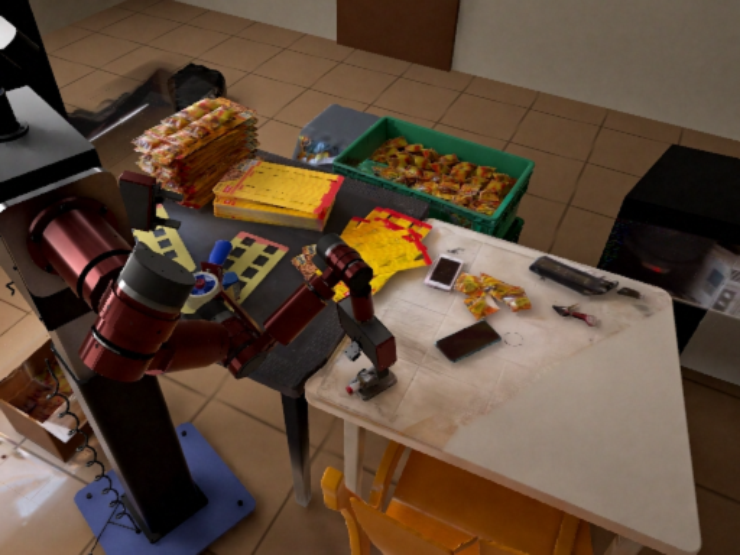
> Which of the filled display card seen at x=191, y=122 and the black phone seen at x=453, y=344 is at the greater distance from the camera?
the filled display card
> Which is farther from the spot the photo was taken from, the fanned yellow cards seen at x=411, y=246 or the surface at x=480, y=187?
the surface at x=480, y=187
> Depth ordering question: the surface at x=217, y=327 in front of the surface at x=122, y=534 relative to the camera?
yes
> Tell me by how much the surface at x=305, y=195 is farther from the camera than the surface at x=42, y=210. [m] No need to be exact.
0.8 m
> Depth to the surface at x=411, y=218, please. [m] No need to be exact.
1.8 m
